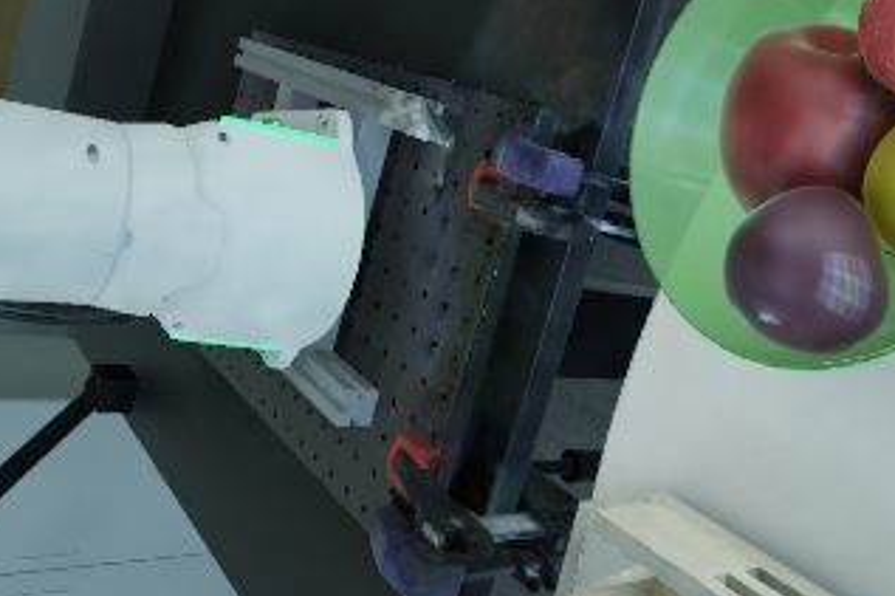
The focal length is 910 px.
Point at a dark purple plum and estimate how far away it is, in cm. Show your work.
Position in the image: (839, 286)
Endpoints: (722, 271), (889, 271)
Size in the image = 889 − 722 = 167 px
Physical size ≈ 5.1 cm
Distance from the camera = focal length × physical size ÷ size in the image = 910 × 5.1 ÷ 167 = 27.8 cm
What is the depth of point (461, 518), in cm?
51.0
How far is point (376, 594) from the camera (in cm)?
60.7
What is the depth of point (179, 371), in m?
0.911
